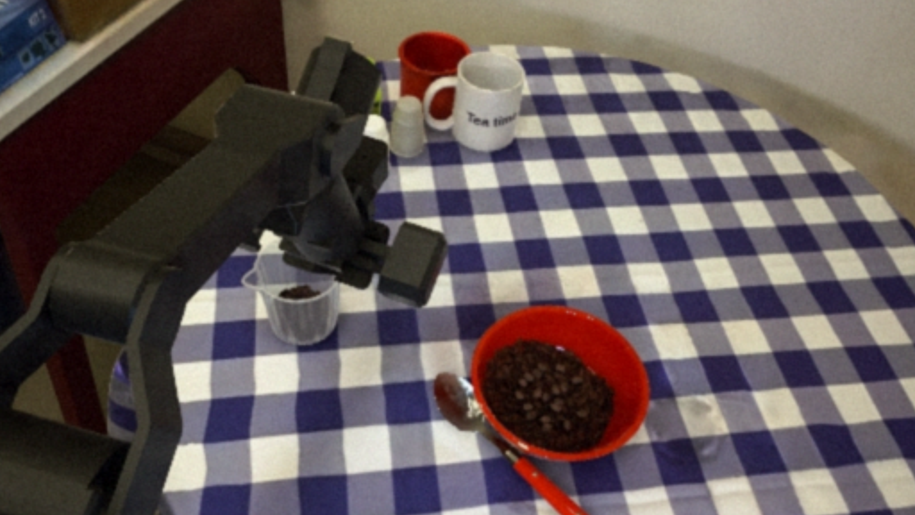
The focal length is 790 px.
Checking the spoon near x=451, y=406 against the white mug near x=490, y=131, the farther from the camera turns out to be the white mug.
The width of the red bowl near x=544, y=324 is 162 millimetres.
The white mug near x=490, y=131 is approximately 115 millimetres in width.
